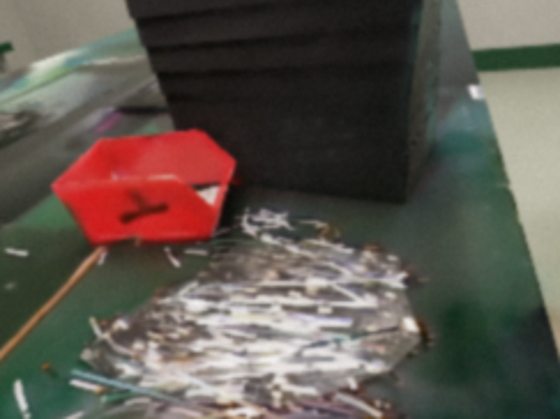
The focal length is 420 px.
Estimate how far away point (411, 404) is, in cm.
22.2
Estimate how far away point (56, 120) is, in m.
0.790
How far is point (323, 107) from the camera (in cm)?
36.1
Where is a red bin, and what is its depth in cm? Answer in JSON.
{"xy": [107, 199], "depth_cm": 35.6}
